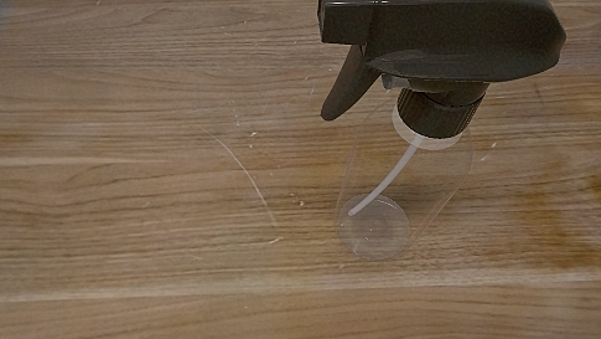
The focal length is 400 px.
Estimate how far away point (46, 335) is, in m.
0.253
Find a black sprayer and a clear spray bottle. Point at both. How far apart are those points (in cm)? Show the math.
Black sprayer: pixel (445, 71), depth ≈ 13.8 cm
Clear spray bottle: pixel (405, 163), depth ≈ 18.1 cm
Gap in the image plane ≈ 2.5 cm
Depth gap = 18.1 - 13.8 = 4.3 cm
Total distance = √(gap in the image plane² + depth gap²) = √(2.5² + 4.3²) = 5.0 cm
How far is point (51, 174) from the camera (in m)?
0.301
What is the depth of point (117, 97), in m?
0.334
